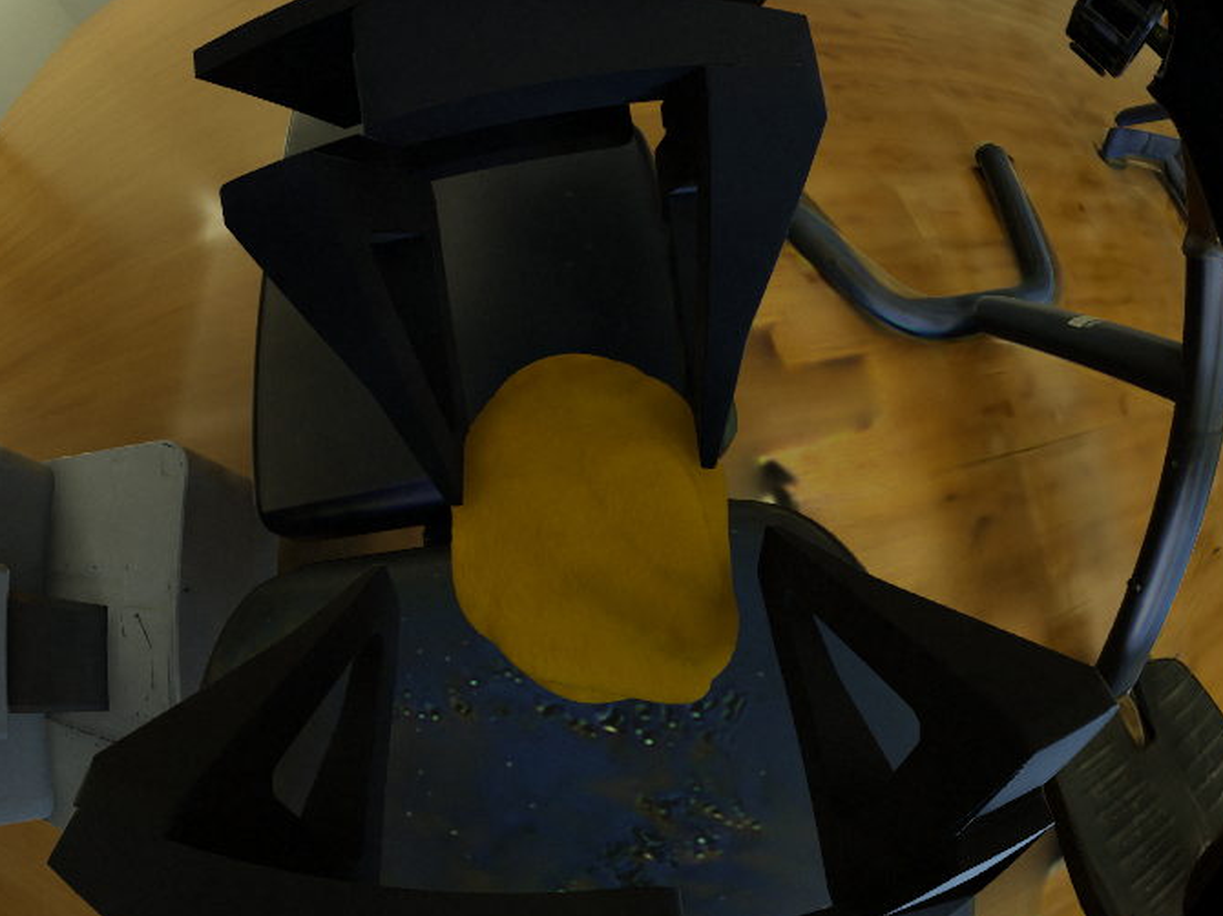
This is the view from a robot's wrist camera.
Hey, how wide's the yellow cloth?
around 2.3 inches
